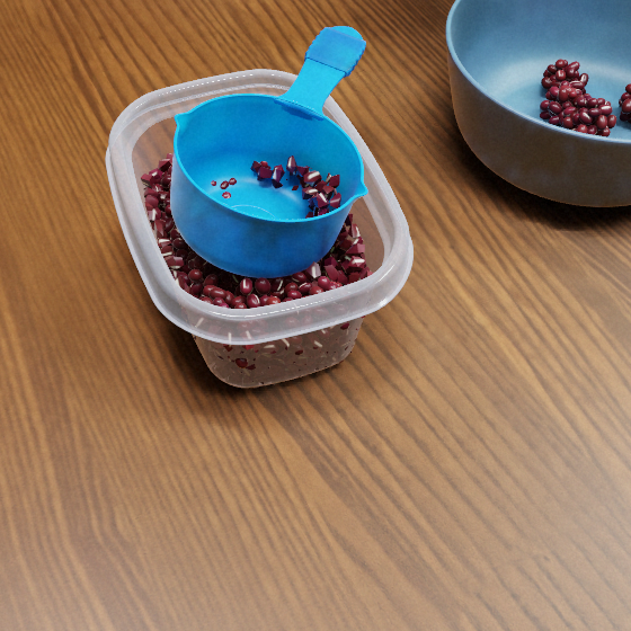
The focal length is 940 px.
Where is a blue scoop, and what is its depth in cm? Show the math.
Position in the image: (301, 127)
Endpoints: (173, 154), (359, 151)
Size in pixels = sqrt((359 - 173)**2 + (154 - 151)**2) = 186 px
Physical size ~ 8.6 cm
Distance = focal length * physical size / size in pixels = 940 * 8.6 / 186 = 43.5 cm
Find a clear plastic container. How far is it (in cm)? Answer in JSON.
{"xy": [383, 248], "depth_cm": 41.6}
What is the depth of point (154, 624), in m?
0.377
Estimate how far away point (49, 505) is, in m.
0.412
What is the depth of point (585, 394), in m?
0.438
